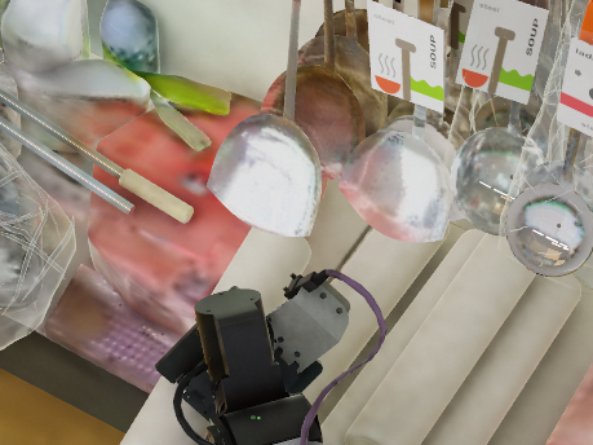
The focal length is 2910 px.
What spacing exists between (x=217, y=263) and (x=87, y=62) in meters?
0.265

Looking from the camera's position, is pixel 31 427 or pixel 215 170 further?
pixel 31 427

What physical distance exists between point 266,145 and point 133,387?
491 mm

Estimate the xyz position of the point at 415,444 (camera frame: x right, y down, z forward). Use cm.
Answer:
(10.8, 20.1, 264.2)

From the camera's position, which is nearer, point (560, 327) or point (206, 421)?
point (206, 421)

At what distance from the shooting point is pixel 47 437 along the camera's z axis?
2.878 metres

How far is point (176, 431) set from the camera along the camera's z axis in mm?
2542

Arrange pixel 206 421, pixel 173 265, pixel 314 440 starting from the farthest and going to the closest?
pixel 173 265 > pixel 206 421 > pixel 314 440

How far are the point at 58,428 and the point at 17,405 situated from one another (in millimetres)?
51

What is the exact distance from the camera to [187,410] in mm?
2556

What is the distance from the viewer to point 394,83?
2.307 metres

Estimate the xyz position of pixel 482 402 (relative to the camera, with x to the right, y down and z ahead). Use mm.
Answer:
(173, 167, 2703)

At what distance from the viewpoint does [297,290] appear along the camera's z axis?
251.0cm

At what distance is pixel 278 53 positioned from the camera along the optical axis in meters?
2.859

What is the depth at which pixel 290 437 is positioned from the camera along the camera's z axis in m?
2.333

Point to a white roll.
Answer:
[488,305]

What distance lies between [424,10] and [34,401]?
83.7 centimetres

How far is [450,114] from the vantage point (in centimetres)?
239.9
